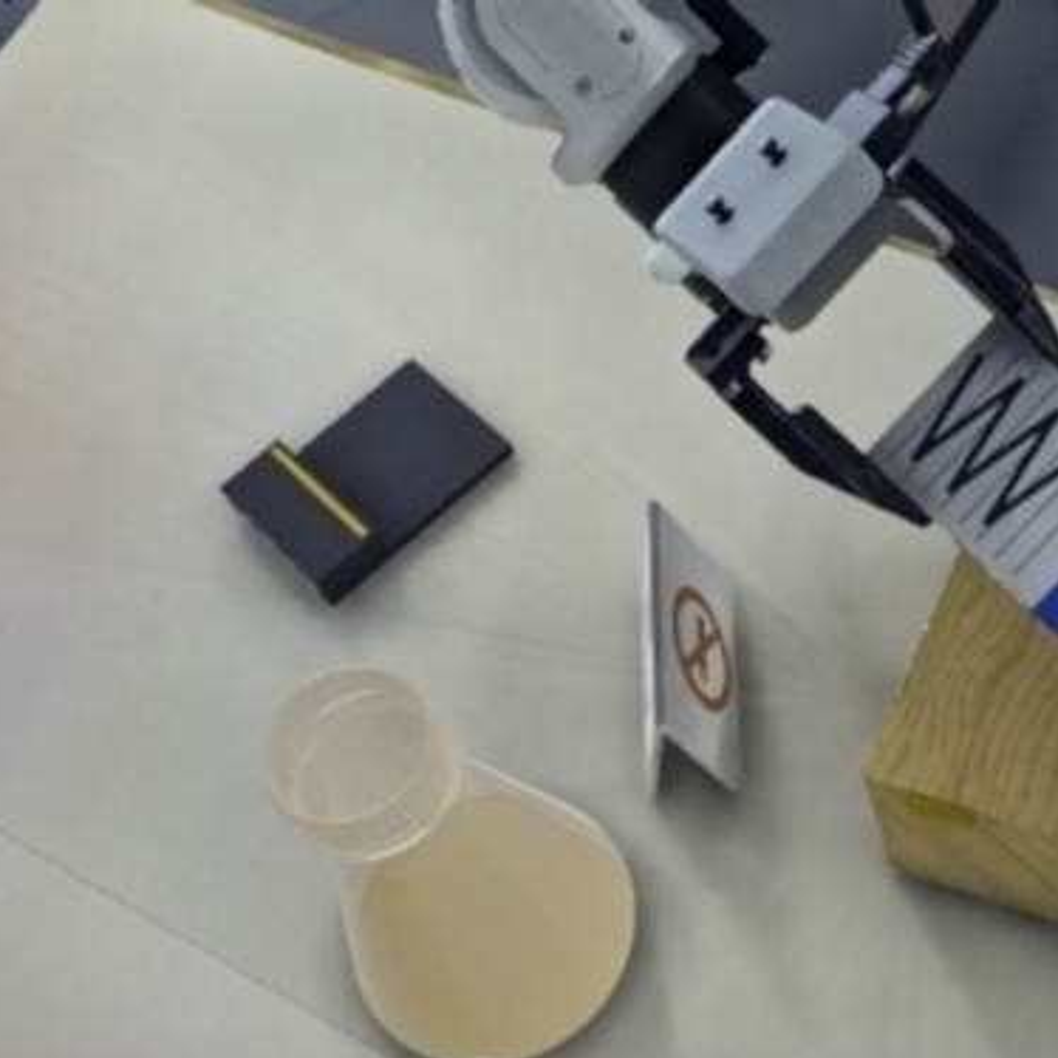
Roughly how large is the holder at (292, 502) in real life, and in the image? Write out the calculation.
Physical size: about 10.2 cm
Edge pixels: (274, 548), (454, 394)
Size in the image = sqrt((454 - 274)^2 + (548 - 394)^2) = 237 px
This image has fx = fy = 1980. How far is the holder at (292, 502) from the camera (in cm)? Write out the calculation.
Distance = focal length * physical size / size in the image = 1980 * 10.2 / 237 = 85.2 cm
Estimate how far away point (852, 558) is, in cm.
77.2
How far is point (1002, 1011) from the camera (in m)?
0.677
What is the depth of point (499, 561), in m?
0.799
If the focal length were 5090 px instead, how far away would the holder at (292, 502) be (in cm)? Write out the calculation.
Distance = focal length * physical size / size in the image = 5090 * 10.2 / 237 = 219.1 cm
